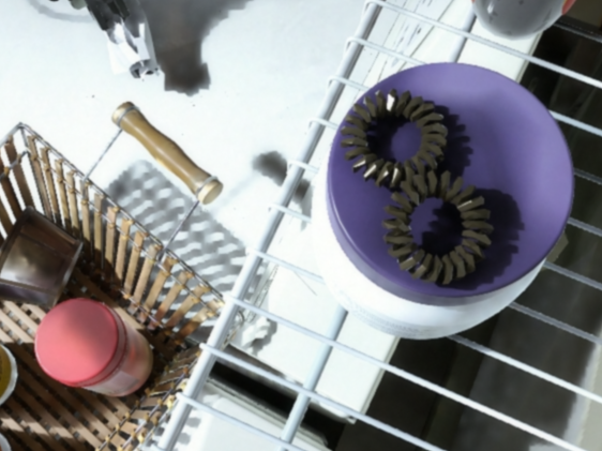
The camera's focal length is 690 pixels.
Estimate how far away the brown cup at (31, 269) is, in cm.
58.1
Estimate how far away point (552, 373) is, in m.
0.92
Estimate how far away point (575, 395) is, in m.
0.80
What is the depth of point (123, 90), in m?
0.70
